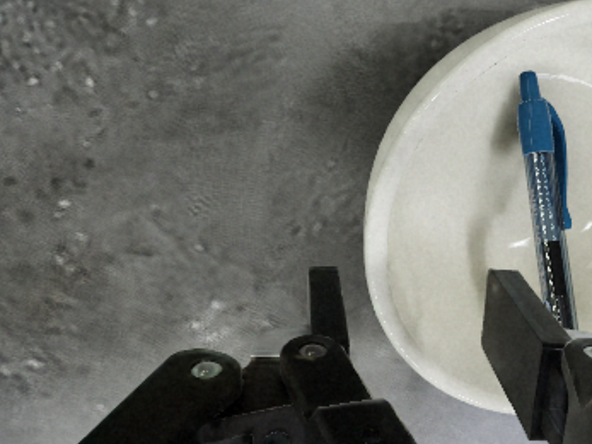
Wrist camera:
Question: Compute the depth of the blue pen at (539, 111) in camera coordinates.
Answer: Roughly 8.7 inches.

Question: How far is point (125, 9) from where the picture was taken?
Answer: Roughly 8.3 inches.

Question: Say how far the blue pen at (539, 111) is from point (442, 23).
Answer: Roughly 1.7 inches.

